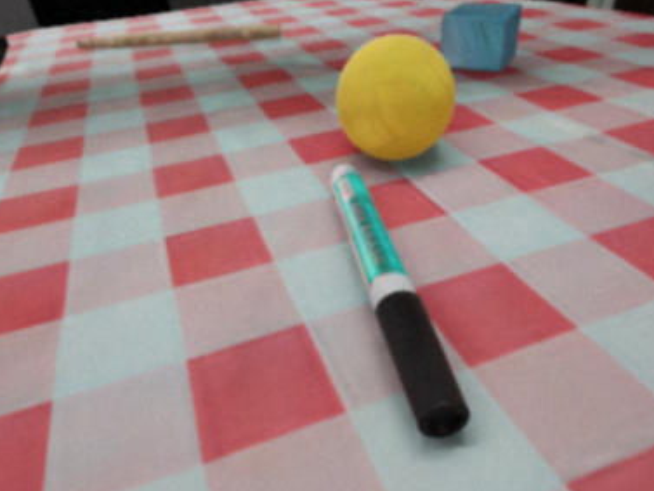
Operator: How much distance separates the camera from the spot at pixel (56, 417) (metres)?
Robot: 0.144
Operator: distance from the yellow ball at (398, 117) to the light wooden stick at (176, 39) (metres)?
Robot: 0.411
Operator: How far does the camera sit from the blue cube at (497, 28) (metres)?
Robot: 0.373
Operator: does the teal marker at (375, 240) sit further than 0.3 m away from the lens
Return a boolean.
Robot: False
